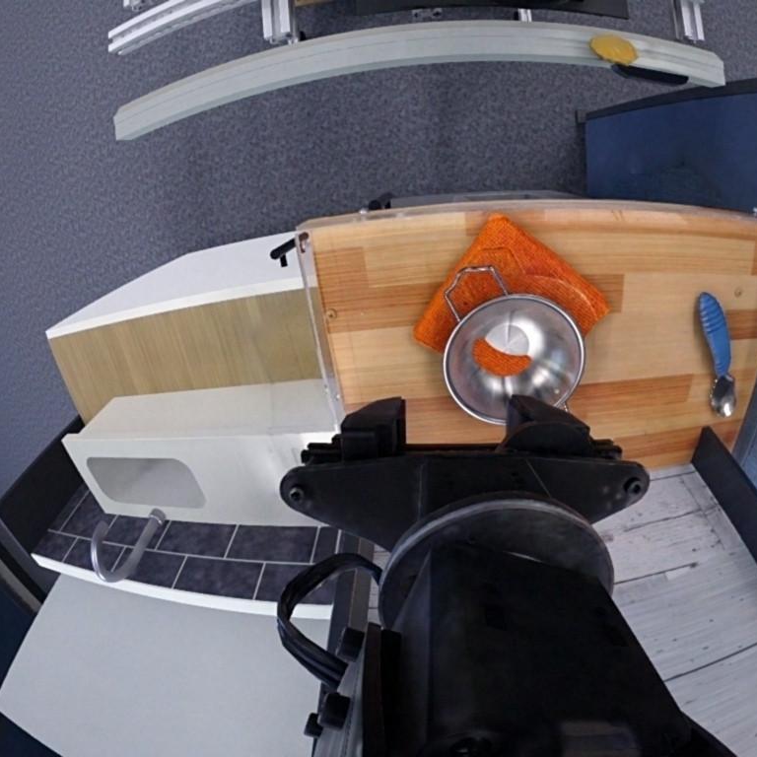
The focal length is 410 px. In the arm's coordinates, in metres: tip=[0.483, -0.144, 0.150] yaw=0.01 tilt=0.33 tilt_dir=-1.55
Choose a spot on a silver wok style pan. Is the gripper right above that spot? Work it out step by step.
Silver wok style pan: pixel (553, 369)
Spot straight below the gripper: (442, 316)
Error right in the image ≈ 0.082 m
Error up in the image ≈ -0.037 m
Image right, in the arm's axes = (cos(yaw), sin(yaw)) = (cos(0.01), sin(0.01)) = (1.000, 0.010)
Image up, in the arm's axes = (-sin(yaw), cos(yaw)) = (-0.010, 1.000)
Move = error right × image right + error up × image up = 0.082 × (1.000, 0.010) + (-0.037) × (-0.010, 1.000) = (0.082, -0.036) m
Goal = tip + move = (0.483, -0.144) + (0.082, -0.036) = (0.565, -0.180) m
Length of the move = √(0.082² + (-0.036)²) = 0.090 m
Lined up (within 0.02 m)? 0.090 ≥ 0.02, so no
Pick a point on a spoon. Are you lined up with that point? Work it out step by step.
Spoon: pixel (709, 303)
Spot straight below the gripper: (442, 316)
Error right in the image ≈ 0.213 m
Error up in the image ≈ 0.020 m
Image right, in the arm's axes = (cos(yaw), sin(yaw)) = (cos(0.01), sin(0.01)) = (1.000, 0.010)
Image up, in the arm's axes = (-sin(yaw), cos(yaw)) = (-0.010, 1.000)
Move = error right × image right + error up × image up = 0.213 × (1.000, 0.010) + 0.020 × (-0.010, 1.000) = (0.213, 0.022) m
Goal = tip + move = (0.483, -0.144) + (0.213, 0.022) = (0.696, -0.122) m
Length of the move = √(0.213² + 0.022²) = 0.214 m
Lined up (within 0.02 m)? 0.214 ≥ 0.02, so no
